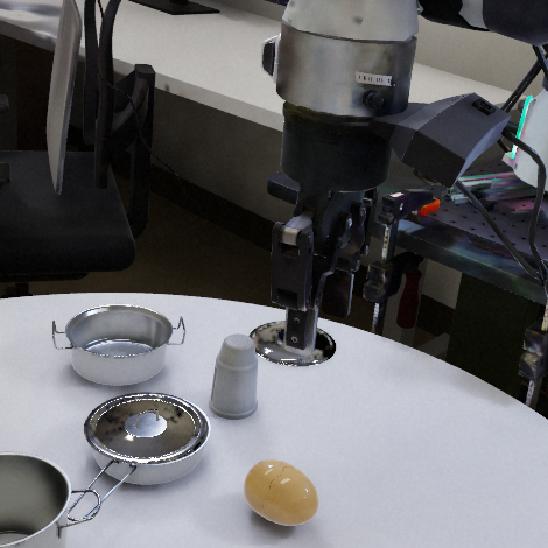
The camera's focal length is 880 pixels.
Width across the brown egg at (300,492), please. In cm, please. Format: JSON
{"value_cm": 4.0}

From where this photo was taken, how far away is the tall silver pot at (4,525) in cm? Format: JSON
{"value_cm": 64.2}

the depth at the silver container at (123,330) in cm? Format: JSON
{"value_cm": 90.0}

